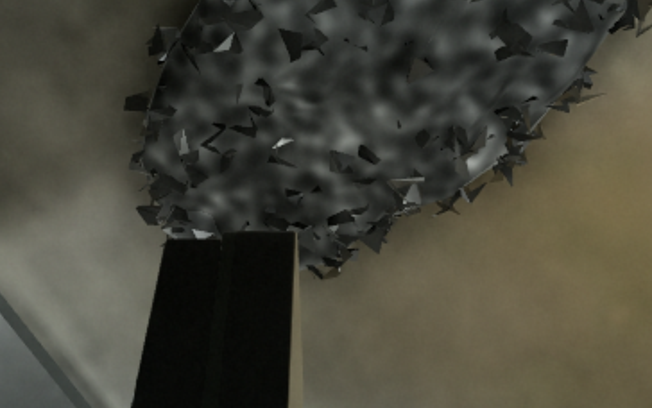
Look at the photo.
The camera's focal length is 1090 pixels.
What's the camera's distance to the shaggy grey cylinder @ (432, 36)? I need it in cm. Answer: 15.7 centimeters
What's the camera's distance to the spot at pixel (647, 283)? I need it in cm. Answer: 18.9 centimeters
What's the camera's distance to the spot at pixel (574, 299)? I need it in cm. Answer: 19.2 centimeters
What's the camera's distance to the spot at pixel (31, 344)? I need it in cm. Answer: 45.5 centimeters
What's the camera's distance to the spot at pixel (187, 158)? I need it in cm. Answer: 17.3 centimeters
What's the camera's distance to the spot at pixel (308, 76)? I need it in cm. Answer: 16.1 centimeters
